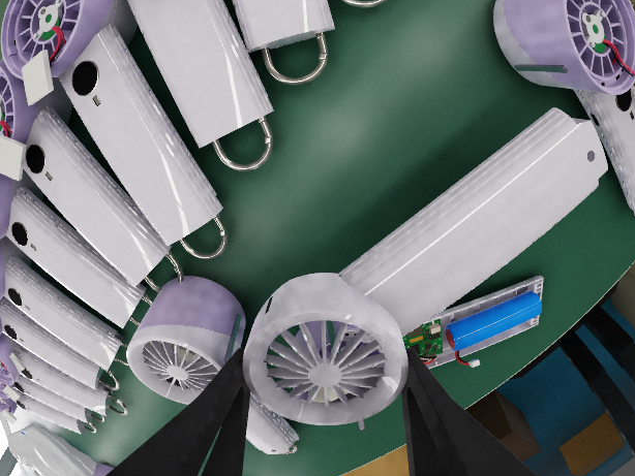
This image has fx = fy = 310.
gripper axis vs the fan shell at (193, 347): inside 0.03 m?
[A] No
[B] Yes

A

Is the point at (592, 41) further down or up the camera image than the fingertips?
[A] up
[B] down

A

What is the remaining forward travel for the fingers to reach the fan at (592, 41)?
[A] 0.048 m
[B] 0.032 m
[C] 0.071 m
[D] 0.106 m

A

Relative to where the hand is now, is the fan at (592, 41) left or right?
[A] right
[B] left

A

